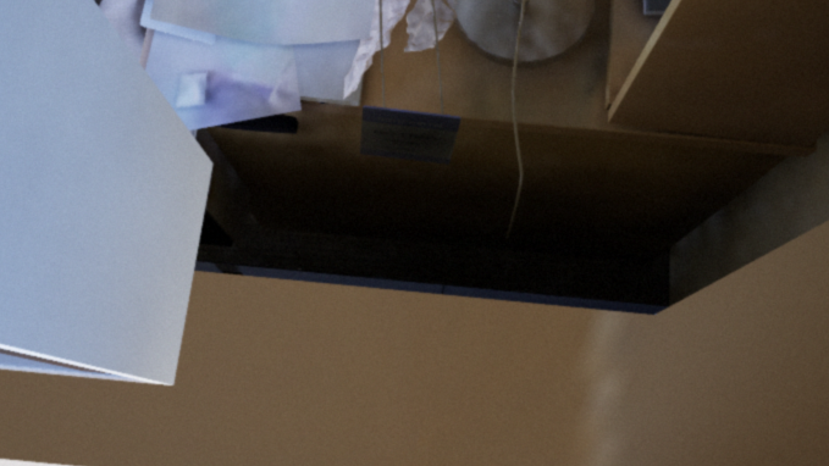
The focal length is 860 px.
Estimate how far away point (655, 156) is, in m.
1.155
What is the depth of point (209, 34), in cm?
103.7
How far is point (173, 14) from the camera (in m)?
1.003
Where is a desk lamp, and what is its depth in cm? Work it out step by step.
Pixel: (550, 10)
Endpoints: (463, 37), (586, 35)
Size in pixels = √((586 − 463)² + (37 − 35)²) = 123 px
Physical size ≈ 14.9 cm
Depth = focal length × physical size / size in pixels = 860 × 14.9 / 123 = 104.2 cm
